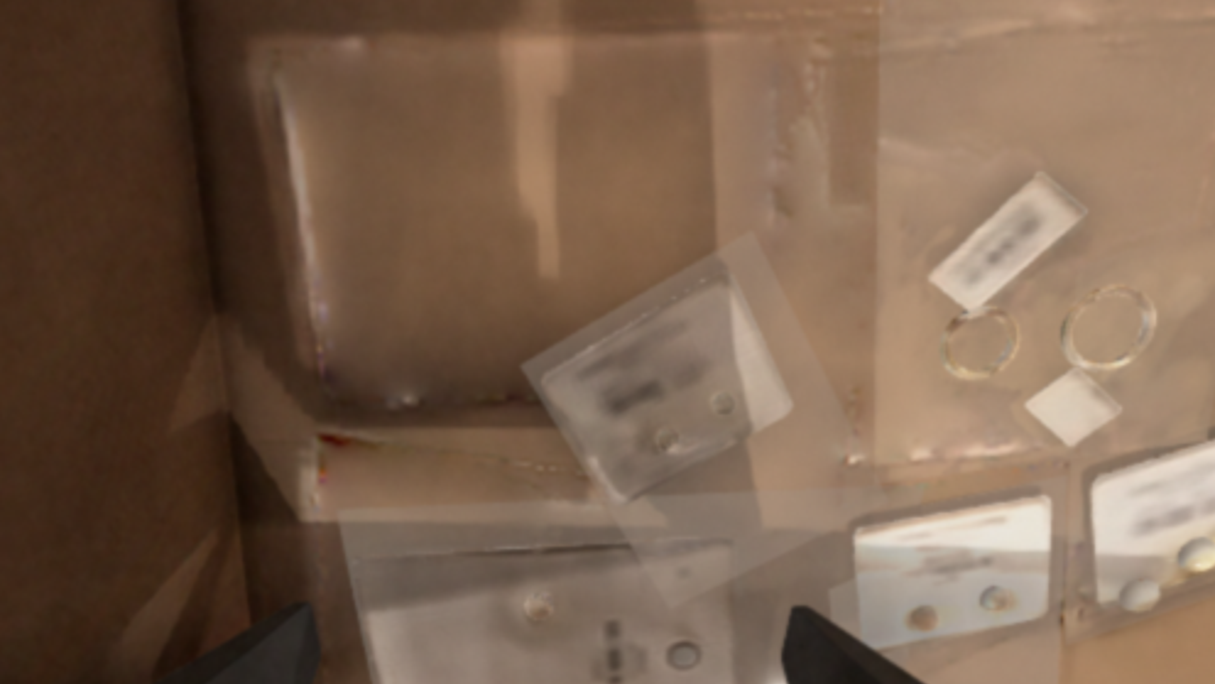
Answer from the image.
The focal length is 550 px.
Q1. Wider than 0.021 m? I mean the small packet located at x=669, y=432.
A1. yes

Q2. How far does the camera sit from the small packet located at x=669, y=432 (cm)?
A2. The camera is 10.3 cm from the small packet located at x=669, y=432.

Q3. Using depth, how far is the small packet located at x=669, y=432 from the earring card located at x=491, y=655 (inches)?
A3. Roughly 2.4 in.

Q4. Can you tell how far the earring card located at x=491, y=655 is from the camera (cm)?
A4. Maybe 11.8 cm.

